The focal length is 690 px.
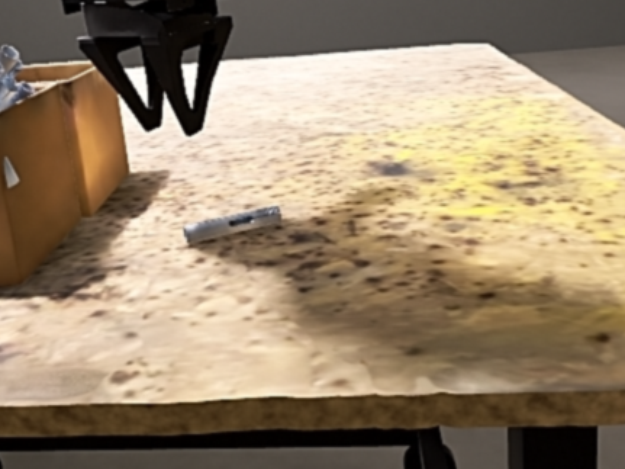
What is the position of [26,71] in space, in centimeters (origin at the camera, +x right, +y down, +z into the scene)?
(-26.7, -15.2, 60.8)

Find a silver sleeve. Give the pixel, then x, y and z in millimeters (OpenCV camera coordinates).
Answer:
(260, 217), at (-40, -16, 506)

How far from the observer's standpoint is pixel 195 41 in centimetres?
42.1

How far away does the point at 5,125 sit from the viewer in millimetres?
418

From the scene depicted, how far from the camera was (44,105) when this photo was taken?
473 mm

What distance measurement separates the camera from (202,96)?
1.462 ft

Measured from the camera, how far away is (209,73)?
441 mm

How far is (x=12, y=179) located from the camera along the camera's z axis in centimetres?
42.3

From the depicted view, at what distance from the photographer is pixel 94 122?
554 mm

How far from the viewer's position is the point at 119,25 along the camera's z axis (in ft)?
1.323
